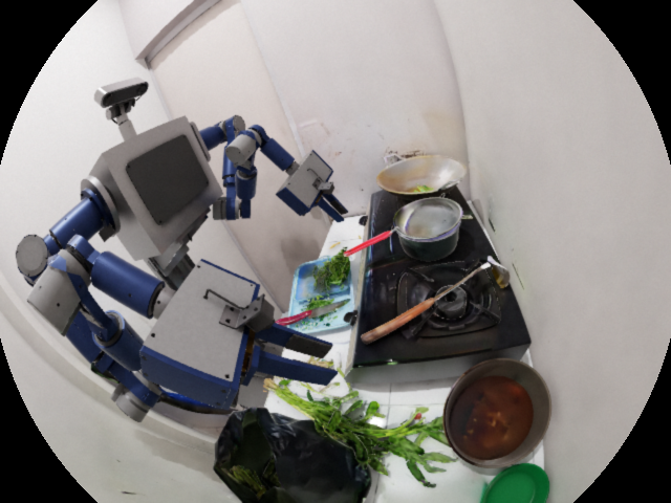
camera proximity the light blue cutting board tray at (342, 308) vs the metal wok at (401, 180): light blue cutting board tray
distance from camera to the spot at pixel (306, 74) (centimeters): 69.2
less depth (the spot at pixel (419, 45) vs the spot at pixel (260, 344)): spot at pixel (419, 45)
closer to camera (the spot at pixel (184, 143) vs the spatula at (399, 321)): spatula at (399, 321)
